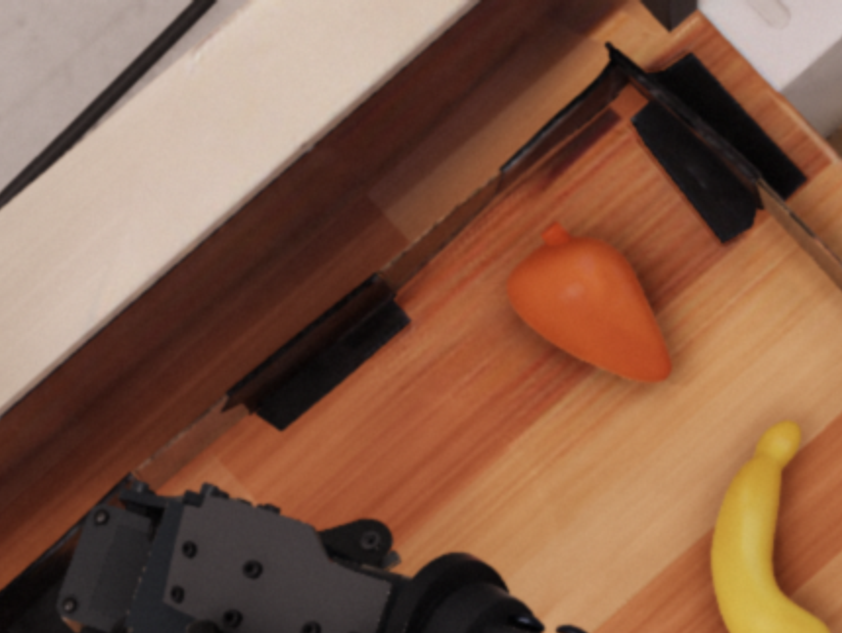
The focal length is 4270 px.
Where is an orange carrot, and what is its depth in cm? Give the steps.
Position in the image: (557, 294)
Edge pixels: (529, 252), (671, 365)
Span in pixels = √((671 - 529)² + (365 - 252)²) = 181 px
Actual span ≈ 5.3 cm
Depth = focal length × actual span / span in pixels = 4270 × 5.3 / 181 = 125.0 cm
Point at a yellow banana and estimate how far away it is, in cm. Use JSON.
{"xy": [739, 541], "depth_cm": 124.4}
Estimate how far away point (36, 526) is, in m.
1.285
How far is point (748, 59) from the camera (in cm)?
128.8
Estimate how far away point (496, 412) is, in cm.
127.6
